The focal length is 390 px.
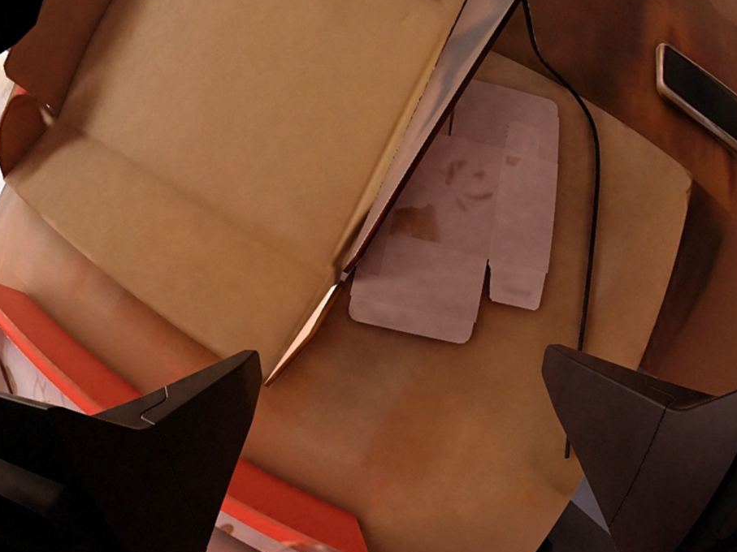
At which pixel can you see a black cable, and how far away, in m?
[533,42], 0.207 m

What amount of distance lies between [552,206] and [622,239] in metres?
0.064

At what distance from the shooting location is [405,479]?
0.739 ft

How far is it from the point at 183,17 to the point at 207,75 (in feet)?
0.241

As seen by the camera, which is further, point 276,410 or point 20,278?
point 20,278

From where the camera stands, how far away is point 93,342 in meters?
0.251

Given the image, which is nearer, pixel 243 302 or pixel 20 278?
pixel 243 302

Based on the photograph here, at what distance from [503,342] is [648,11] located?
41.4 cm

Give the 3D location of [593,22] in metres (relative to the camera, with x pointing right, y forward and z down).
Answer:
(0.223, 0.278, -0.252)

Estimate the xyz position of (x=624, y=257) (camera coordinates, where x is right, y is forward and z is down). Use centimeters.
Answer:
(18.7, 23.9, -1.4)

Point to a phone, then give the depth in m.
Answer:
(700, 95), 0.251 m

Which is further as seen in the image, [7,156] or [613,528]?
[7,156]

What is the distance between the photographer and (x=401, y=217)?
0.816ft

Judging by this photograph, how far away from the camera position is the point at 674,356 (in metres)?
0.229

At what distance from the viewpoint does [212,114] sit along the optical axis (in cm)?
24.7

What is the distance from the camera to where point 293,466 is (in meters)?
0.230

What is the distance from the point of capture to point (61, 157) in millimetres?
266

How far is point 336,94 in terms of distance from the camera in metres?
0.224

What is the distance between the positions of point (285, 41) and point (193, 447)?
0.830 ft
